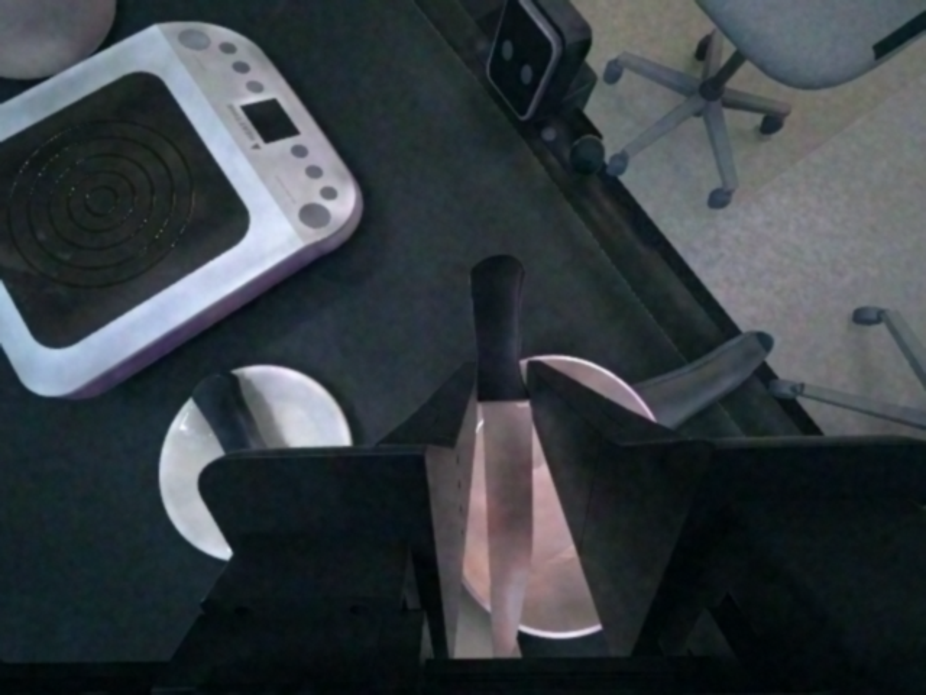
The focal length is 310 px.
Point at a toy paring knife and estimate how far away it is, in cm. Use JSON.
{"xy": [236, 423], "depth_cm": 15.5}
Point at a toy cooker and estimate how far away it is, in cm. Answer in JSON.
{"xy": [206, 139], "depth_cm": 15.9}
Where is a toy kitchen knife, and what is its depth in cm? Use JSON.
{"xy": [507, 453], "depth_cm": 10.1}
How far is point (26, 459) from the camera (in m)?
0.17
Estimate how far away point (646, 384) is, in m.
0.16
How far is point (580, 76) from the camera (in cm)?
19.2
